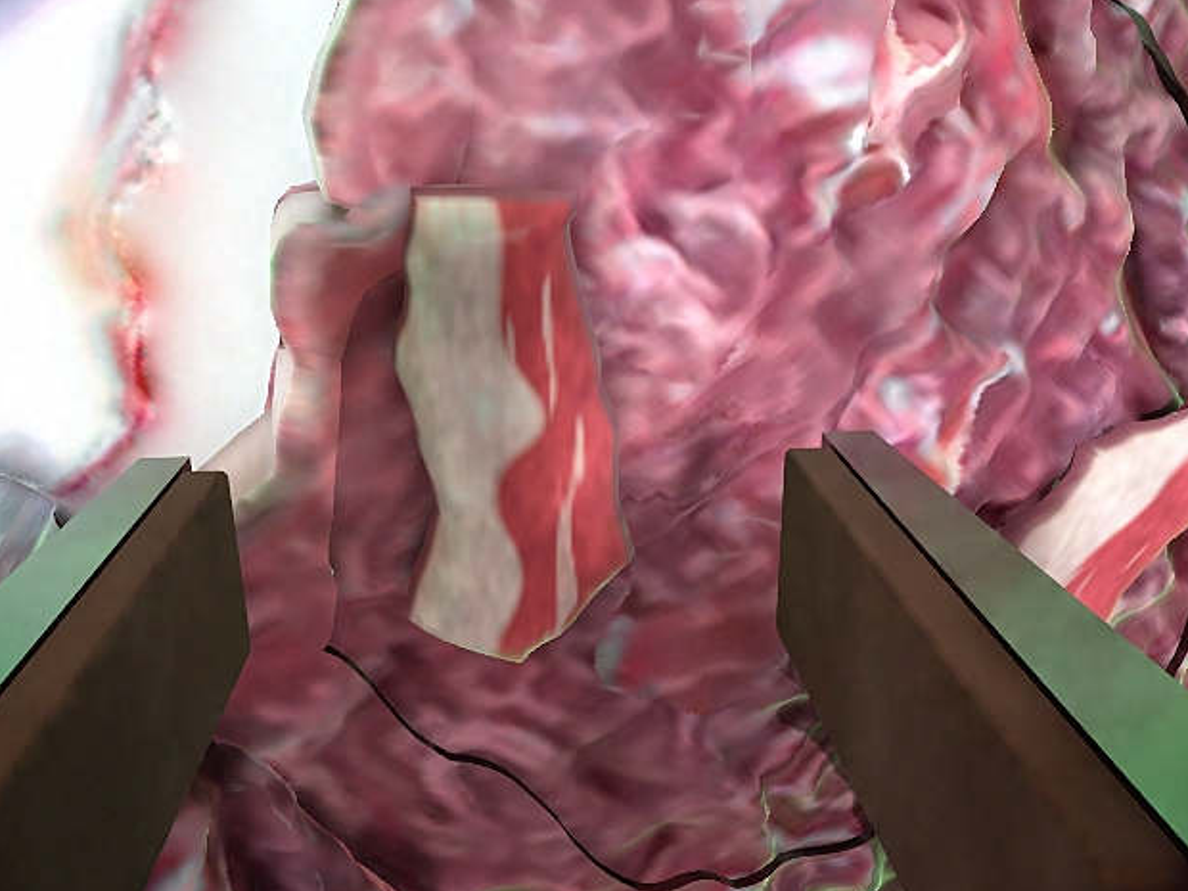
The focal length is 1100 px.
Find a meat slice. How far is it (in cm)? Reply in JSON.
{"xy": [491, 307], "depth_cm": 11.0}
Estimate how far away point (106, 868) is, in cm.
5.5
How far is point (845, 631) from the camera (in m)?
0.07
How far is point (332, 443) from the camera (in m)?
0.12
